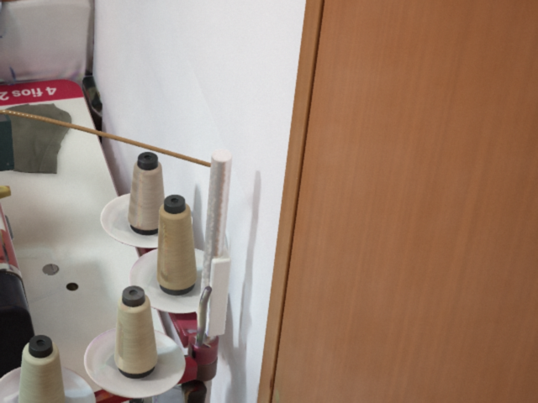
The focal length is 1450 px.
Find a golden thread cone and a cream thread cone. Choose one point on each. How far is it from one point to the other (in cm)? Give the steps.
Golden thread cone: at (180, 248), depth ≈ 186.3 cm
Cream thread cone: at (130, 329), depth ≈ 177.3 cm
Offset in the image plane ≈ 11.2 cm
Depth offset = 186.3 − 177.3 = 9.0 cm
Total distance = √(offset in the image plane² + depth offset²) = √(11.2² + 9.0²) = 14.4 cm
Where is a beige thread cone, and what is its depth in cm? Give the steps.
Location: (150, 175)
Edge pixels: (130, 191), (164, 195)
Size in pixels = √((164 − 130)² + (195 − 191)²) = 34 px
Actual size ≈ 4.7 cm
Distance from the camera = focal length × actual size / size in pixels = 1450 × 4.7 / 34 = 200.4 cm
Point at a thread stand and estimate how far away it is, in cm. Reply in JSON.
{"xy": [100, 351], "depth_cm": 184.7}
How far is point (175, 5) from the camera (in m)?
2.042
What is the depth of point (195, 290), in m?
1.922
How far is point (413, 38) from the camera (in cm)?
116.7
